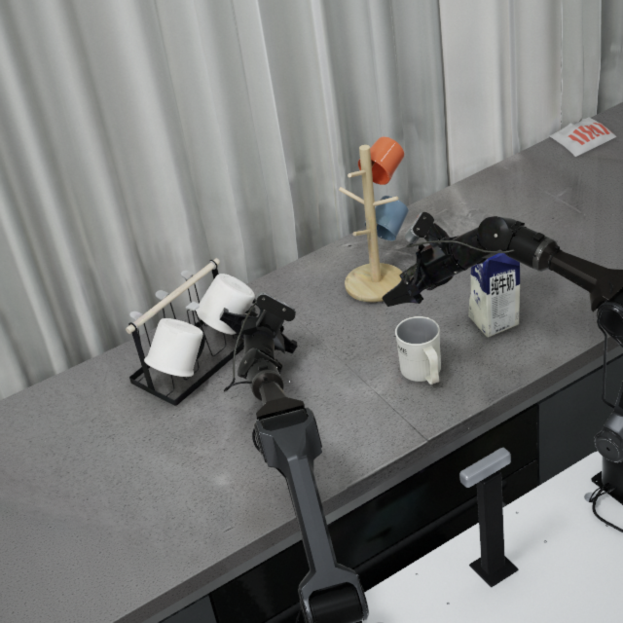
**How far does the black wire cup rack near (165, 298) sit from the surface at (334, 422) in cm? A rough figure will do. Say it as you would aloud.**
Forty centimetres.

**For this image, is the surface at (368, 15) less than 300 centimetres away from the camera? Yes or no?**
Yes.

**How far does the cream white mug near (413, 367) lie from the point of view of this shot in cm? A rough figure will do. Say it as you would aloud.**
Two hundred eighteen centimetres.

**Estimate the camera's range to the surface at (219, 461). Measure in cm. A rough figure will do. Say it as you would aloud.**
Two hundred ten centimetres.

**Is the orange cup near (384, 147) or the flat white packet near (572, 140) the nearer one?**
The orange cup.

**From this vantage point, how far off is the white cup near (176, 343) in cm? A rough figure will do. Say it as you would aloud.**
Two hundred fifteen centimetres.

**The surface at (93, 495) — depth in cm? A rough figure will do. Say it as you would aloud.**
Two hundred eight centimetres.

